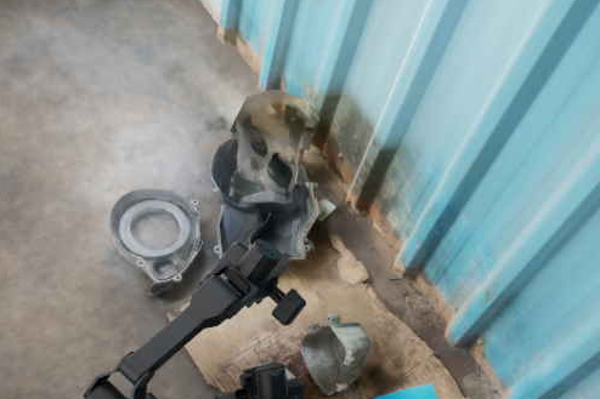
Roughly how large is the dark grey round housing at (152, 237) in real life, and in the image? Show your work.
Real size: about 21.8 cm
Endpoints: (124, 257), (199, 206)
Size in pixels = sqrt((199 - 124)^2 + (257 - 206)^2) = 91 px
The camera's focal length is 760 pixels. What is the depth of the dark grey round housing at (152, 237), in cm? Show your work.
Distance = focal length * real size / size in pixels = 760 * 21.8 / 91 = 182.1 cm
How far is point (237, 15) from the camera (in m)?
2.097
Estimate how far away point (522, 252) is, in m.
1.520
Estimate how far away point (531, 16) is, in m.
1.293
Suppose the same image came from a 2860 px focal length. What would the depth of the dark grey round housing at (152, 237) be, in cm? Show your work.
Distance = focal length * real size / size in pixels = 2860 * 21.8 / 91 = 685.1 cm
